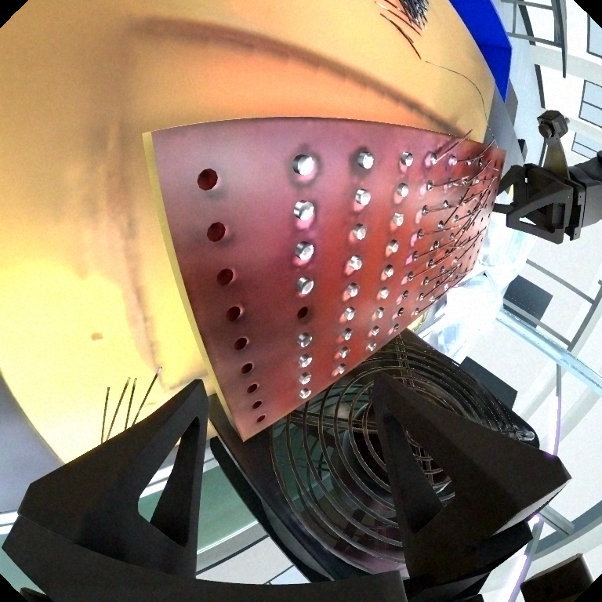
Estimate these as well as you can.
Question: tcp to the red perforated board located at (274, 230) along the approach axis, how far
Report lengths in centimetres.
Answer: 0.9 centimeters.

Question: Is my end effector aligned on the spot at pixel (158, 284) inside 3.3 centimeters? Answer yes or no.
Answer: No.

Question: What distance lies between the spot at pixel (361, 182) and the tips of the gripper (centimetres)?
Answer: 8.5 centimeters.

